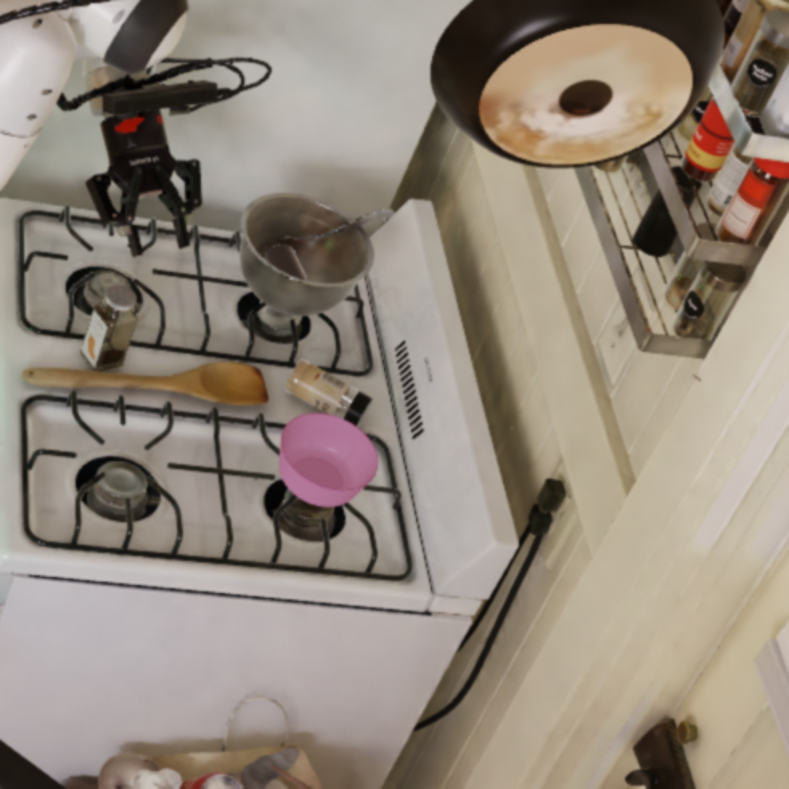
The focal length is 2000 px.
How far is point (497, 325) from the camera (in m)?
2.570
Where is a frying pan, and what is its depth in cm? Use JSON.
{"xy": [531, 73], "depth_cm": 173.5}
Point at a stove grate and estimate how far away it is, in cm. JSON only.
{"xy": [29, 466], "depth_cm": 227.5}
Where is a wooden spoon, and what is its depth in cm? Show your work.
Location: (200, 384)
Edges: (29, 383), (264, 383)
Apparent size = 264 − 29 = 235 px
Physical size ≈ 29.6 cm
Depth = focal length × physical size ÷ apparent size = 2000 × 29.6 ÷ 235 = 251.9 cm
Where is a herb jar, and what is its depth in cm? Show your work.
Location: (756, 89)
Edges: (747, 53), (783, 71)
Apparent size = √((783 − 747)² + (71 − 53)²) = 40 px
Physical size ≈ 3.7 cm
Depth = focal length × physical size ÷ apparent size = 2000 × 3.7 ÷ 40 = 185.0 cm
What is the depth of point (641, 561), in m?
2.051
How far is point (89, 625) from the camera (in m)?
2.261
